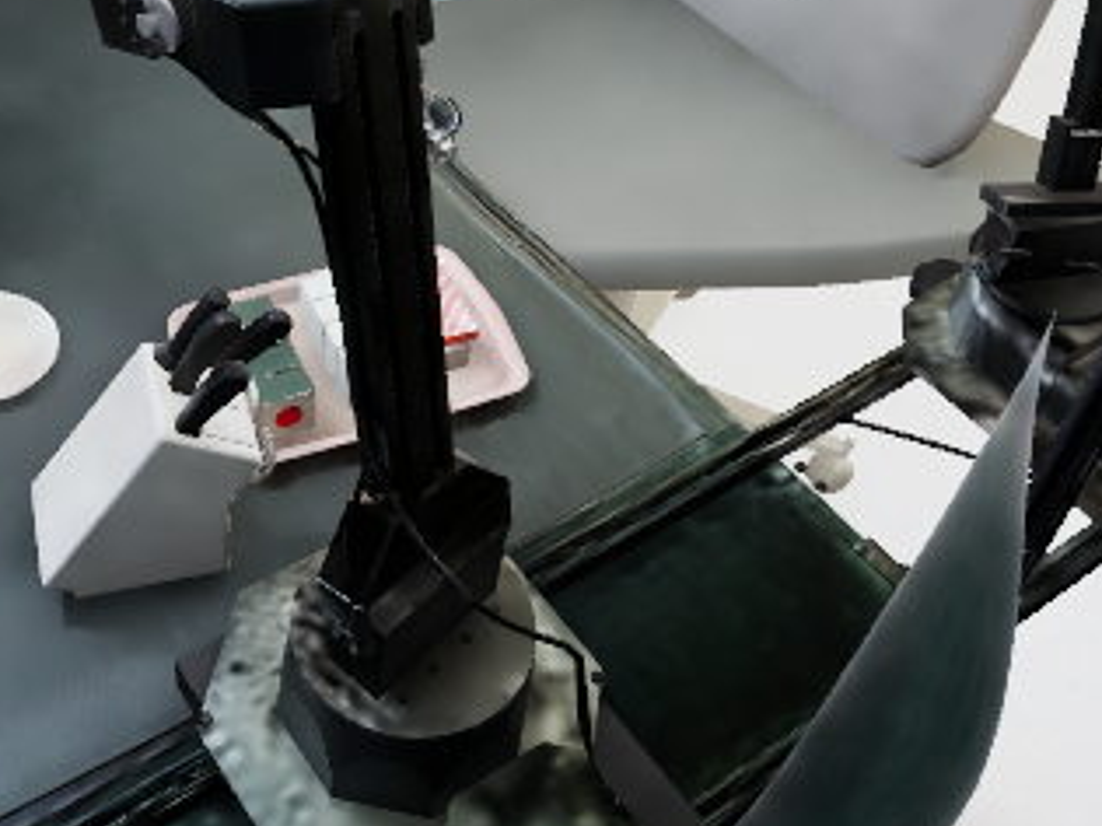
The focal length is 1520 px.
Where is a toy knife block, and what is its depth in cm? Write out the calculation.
Location: (117, 484)
Endpoints: (63, 445), (227, 534)
Size in pixels = √((227 − 63)² + (534 − 445)²) = 187 px
True size ≈ 11.1 cm
Distance from the camera = focal length × true size / size in pixels = 1520 × 11.1 / 187 = 90.2 cm
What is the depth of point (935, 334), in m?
1.048
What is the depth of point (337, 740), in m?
0.732
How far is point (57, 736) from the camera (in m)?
0.824
